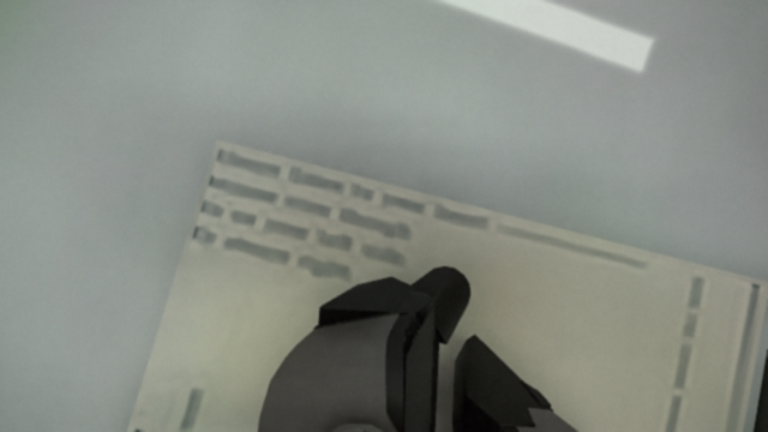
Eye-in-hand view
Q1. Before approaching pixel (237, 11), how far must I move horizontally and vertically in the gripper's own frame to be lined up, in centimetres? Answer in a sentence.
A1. Shift 5.4 centimeters left and 8.0 centimeters up.

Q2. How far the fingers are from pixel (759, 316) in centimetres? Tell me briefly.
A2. 7.8 centimeters, roughly.

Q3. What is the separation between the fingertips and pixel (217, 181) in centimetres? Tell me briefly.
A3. Approximately 7.3 centimeters.

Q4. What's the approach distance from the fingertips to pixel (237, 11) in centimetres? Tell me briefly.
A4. Around 4.6 centimeters to go.

